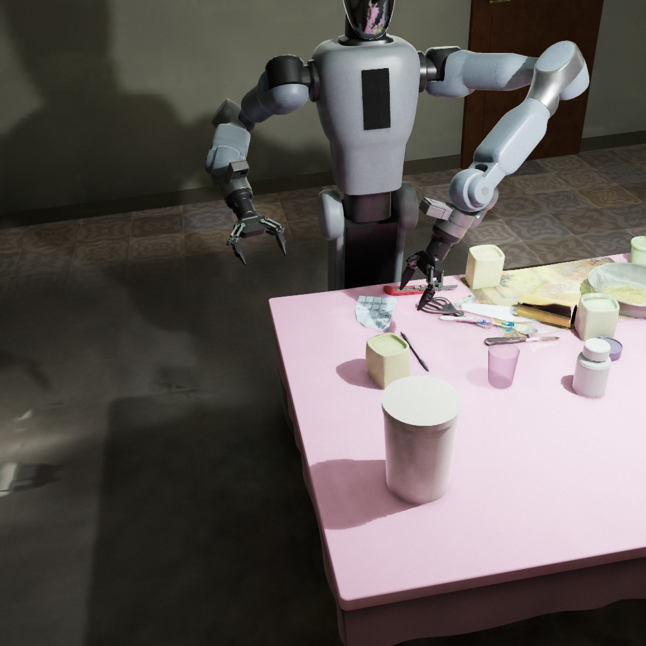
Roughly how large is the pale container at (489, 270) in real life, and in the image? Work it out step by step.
True size ≈ 12.0 cm
Edges: (482, 288), (487, 244)
Size in pixels = √((487 - 482)² + (288 - 244)²) = 44 px
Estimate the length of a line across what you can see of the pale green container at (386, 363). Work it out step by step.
True size ≈ 10.1 cm
Edges: (366, 362), (409, 358)
Size in pixels = √((409 - 366)² + (362 - 358)²) = 43 px
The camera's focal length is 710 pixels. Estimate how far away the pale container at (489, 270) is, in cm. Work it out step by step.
Depth = focal length · true size / size in pixels = 710 · 12.0 / 44 = 193.6 cm
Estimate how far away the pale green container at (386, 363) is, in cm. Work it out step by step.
Depth = focal length · true size / size in pixels = 710 · 10.1 / 43 = 166.8 cm
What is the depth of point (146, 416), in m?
2.624
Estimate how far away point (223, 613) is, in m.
1.916
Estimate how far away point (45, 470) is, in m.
2.403
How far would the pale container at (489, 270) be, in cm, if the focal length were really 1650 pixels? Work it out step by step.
Depth = focal length · true size / size in pixels = 1650 · 12.0 / 44 = 450.0 cm
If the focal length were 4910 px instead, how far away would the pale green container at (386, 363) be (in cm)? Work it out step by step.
Depth = focal length · true size / size in pixels = 4910 · 10.1 / 43 = 1153.3 cm
